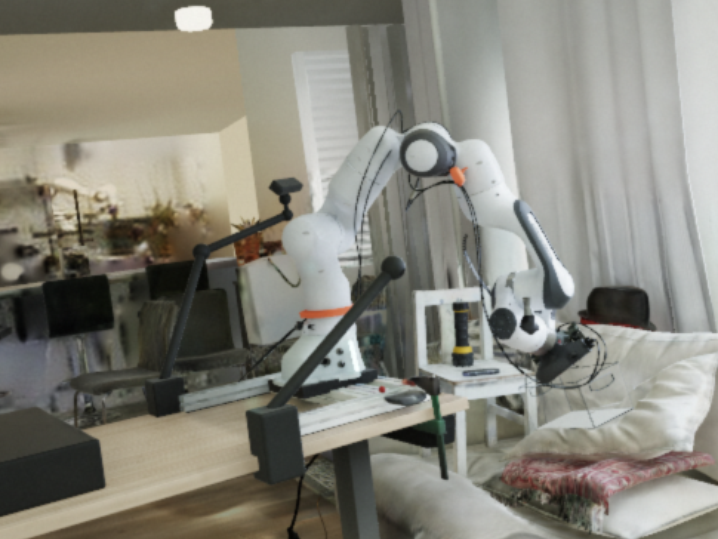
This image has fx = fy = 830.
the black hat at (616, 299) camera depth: 2.5 m.
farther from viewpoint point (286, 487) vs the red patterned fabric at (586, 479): Point (286, 487).
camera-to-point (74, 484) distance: 1.4 m.
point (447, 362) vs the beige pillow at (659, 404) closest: The beige pillow at (659, 404).
